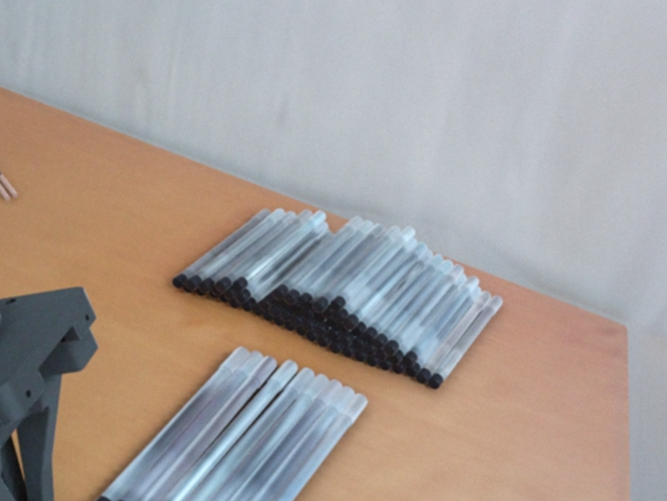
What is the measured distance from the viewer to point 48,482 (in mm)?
285

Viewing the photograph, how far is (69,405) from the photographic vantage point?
39.0 centimetres

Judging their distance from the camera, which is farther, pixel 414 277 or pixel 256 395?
pixel 414 277

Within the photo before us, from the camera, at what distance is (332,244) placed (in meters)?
0.543

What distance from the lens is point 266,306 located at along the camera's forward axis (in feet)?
1.595

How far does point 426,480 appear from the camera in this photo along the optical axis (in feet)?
1.285

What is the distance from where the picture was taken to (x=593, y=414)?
47.4cm

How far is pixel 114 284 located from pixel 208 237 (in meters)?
0.103

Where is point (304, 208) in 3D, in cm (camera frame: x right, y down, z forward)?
(-2.8, -4.2, 65.9)

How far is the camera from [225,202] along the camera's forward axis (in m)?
0.635

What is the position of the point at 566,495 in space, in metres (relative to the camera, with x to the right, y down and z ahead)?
(0.146, 0.154, 0.402)

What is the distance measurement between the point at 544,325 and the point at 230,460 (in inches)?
12.48

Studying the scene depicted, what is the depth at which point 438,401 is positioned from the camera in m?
0.453

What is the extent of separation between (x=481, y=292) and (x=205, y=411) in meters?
0.280

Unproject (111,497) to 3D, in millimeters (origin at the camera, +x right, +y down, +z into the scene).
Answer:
(-110, 122, 333)

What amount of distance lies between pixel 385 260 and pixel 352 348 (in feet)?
0.295

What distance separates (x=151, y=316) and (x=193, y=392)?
80 millimetres

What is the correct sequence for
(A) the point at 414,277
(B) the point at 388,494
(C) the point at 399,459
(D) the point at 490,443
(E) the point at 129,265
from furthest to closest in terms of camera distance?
(A) the point at 414,277 → (E) the point at 129,265 → (D) the point at 490,443 → (C) the point at 399,459 → (B) the point at 388,494

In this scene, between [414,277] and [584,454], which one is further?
[414,277]

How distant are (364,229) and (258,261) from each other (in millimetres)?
104

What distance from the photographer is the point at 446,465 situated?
0.405m

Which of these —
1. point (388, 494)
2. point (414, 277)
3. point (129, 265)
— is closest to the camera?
point (388, 494)

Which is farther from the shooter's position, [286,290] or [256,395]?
[286,290]
